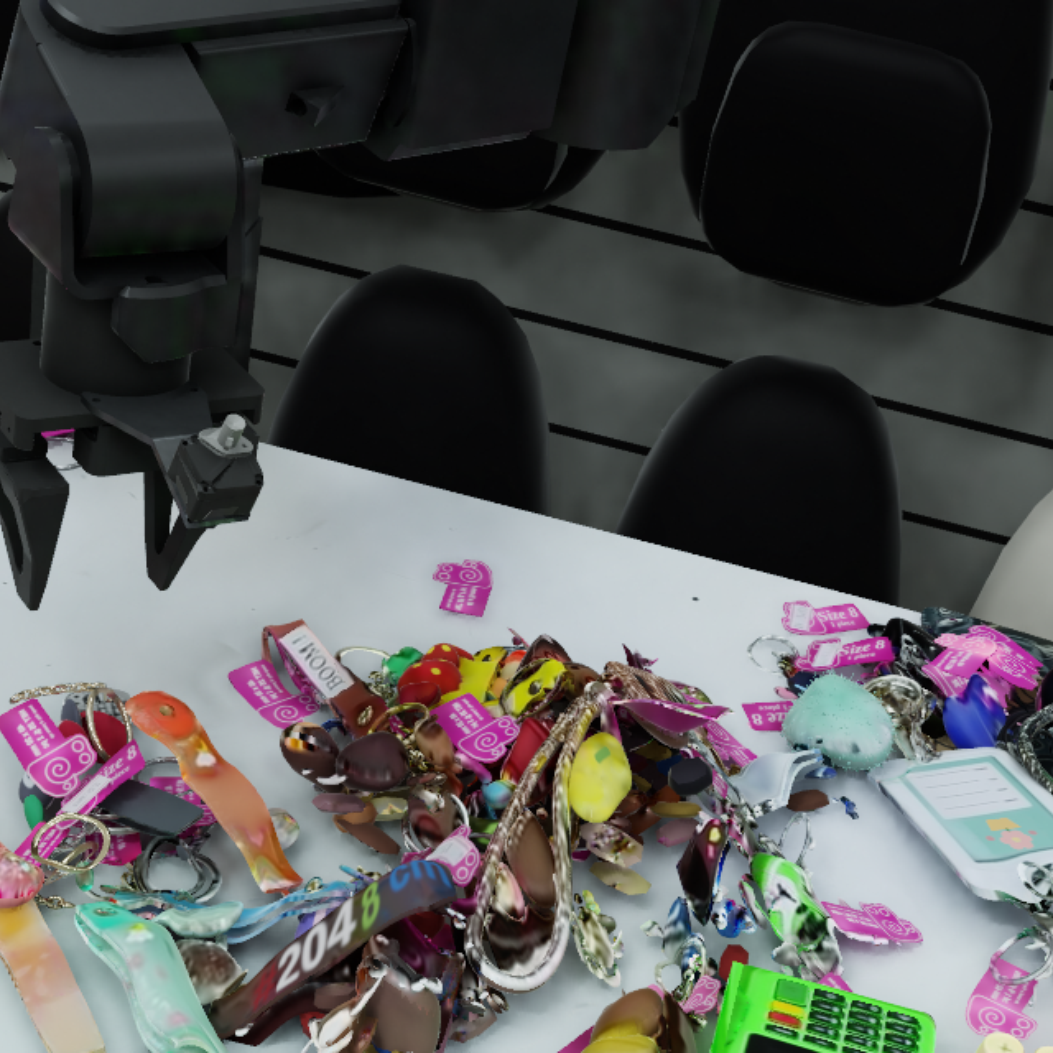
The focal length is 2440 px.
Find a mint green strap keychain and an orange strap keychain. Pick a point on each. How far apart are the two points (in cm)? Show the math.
Mint green strap keychain: pixel (162, 991), depth ≈ 91.2 cm
Orange strap keychain: pixel (199, 770), depth ≈ 99.5 cm
Gap across the image ≈ 7.4 cm
Depth gap = 99.5 - 91.2 = 8.3 cm
Distance = sqrt(gap across the image^2 + depth gap^2) = sqrt(7.4^2 + 8.3^2) = 11.1 cm
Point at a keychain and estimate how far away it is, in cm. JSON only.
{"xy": [2, 904], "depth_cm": 95.1}
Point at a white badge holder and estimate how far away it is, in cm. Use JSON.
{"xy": [1004, 816], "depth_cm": 108.4}
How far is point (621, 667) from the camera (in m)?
1.050
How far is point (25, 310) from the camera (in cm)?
232.0
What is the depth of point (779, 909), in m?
1.013
